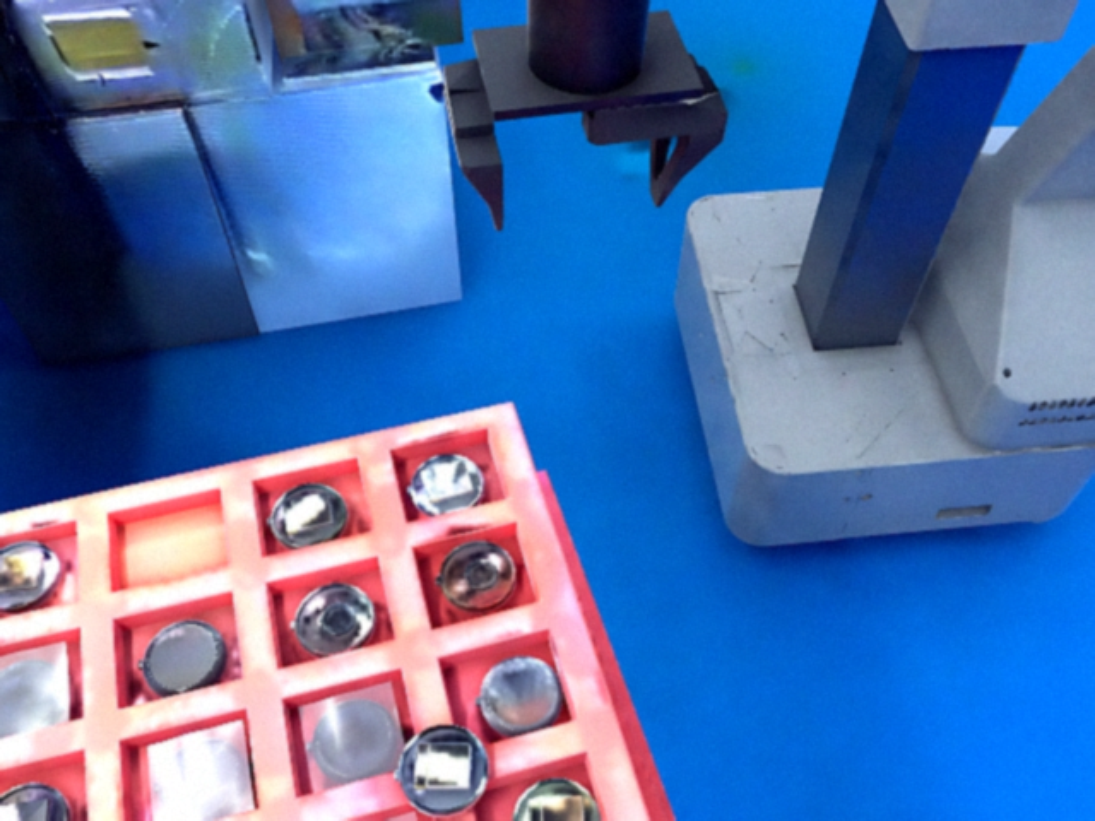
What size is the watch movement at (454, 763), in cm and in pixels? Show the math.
Physical span: about 4.4 cm
Endpoints: (405, 795), (482, 745)
Span in pixels = sqrt((482 - 405)^2 + (795 - 745)^2) = 92 px
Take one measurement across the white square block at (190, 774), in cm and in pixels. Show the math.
Physical span: about 5.0 cm
Endpoints: (149, 780), (249, 767)
Span in pixels = sqrt((249 - 149)^2 + (780 - 767)^2) = 101 px
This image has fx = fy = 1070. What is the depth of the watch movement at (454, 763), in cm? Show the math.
Depth = focal length * physical span / span in pixels = 1070 * 4.4 / 92 = 51.2 cm
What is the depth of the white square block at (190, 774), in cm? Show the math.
Depth = focal length * physical span / span in pixels = 1070 * 5.0 / 101 = 53.0 cm
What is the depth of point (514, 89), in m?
0.508
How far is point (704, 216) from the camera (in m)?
1.583
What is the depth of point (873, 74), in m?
1.159
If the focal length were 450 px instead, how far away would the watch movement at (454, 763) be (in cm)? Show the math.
Depth = focal length * physical span / span in pixels = 450 * 4.4 / 92 = 21.5 cm
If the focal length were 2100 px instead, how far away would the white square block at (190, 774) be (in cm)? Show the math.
Depth = focal length * physical span / span in pixels = 2100 * 5.0 / 101 = 104.0 cm
